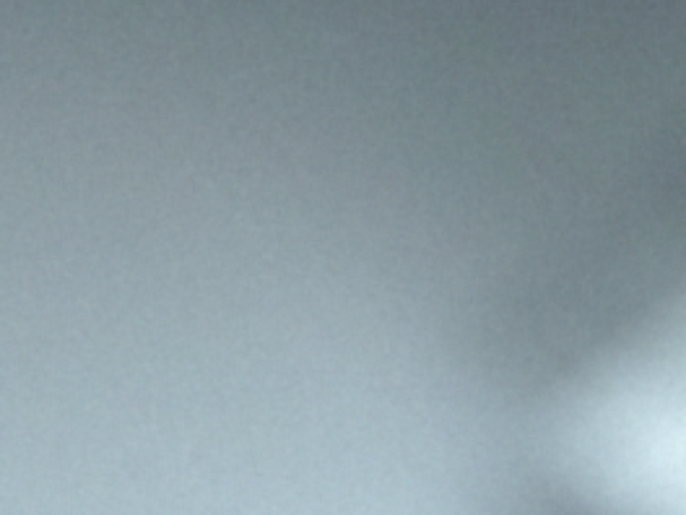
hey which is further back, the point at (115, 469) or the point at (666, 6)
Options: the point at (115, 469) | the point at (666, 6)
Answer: the point at (115, 469)
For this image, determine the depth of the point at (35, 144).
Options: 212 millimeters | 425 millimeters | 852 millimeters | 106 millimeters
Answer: 212 millimeters
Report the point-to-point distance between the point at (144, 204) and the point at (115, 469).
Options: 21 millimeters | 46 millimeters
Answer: 46 millimeters
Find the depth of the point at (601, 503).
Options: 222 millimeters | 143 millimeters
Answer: 222 millimeters
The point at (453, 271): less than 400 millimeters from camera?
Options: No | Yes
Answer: Yes
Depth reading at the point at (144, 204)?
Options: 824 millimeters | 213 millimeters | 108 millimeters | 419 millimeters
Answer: 213 millimeters
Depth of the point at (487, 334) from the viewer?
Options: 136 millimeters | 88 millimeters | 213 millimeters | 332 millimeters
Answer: 213 millimeters
